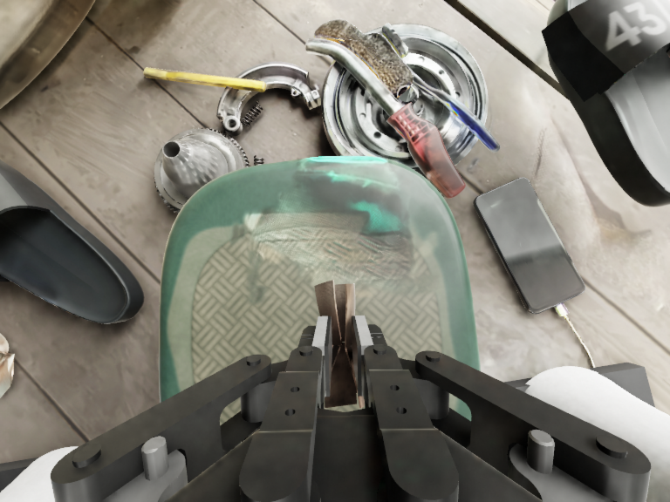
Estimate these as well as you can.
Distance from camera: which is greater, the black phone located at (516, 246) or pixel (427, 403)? The black phone located at (516, 246).
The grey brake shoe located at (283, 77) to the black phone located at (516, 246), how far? 341mm.
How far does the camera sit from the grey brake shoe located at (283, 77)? 355mm.
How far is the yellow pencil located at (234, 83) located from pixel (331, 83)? 113mm.
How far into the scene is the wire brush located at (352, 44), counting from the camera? 319mm.
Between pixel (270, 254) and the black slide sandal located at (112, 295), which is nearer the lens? Pixel (270, 254).
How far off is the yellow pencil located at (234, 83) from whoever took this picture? 340mm.
